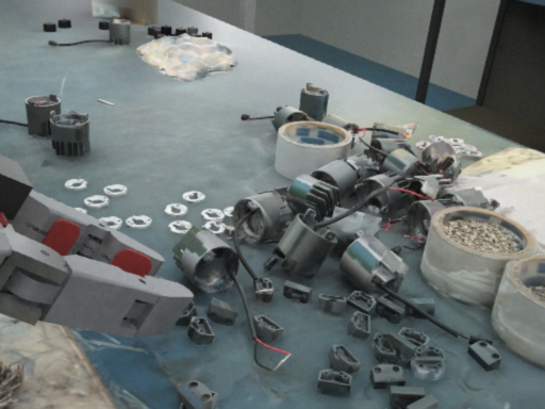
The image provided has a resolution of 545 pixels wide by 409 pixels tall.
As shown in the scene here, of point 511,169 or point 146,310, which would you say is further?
point 511,169

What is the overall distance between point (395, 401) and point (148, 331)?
0.179 m

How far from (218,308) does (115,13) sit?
1.177 meters

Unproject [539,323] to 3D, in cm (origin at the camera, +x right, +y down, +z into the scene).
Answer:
(20.5, 9.1, 46.9)

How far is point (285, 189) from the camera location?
27.30 inches

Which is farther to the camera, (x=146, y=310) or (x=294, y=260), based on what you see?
(x=294, y=260)

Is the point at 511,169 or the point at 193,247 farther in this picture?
the point at 511,169

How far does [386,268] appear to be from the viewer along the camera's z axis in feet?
1.735

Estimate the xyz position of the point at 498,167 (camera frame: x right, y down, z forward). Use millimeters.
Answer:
(308, -50, 830)

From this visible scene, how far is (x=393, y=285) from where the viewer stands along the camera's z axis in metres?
0.530

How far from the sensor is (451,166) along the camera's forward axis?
76.8 cm

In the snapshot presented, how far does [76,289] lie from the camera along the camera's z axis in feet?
1.188

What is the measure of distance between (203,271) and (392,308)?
16.4cm

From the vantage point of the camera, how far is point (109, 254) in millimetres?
472

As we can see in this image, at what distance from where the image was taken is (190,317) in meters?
0.484

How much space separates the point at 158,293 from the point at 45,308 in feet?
0.249

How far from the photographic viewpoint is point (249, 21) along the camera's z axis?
4.978 feet

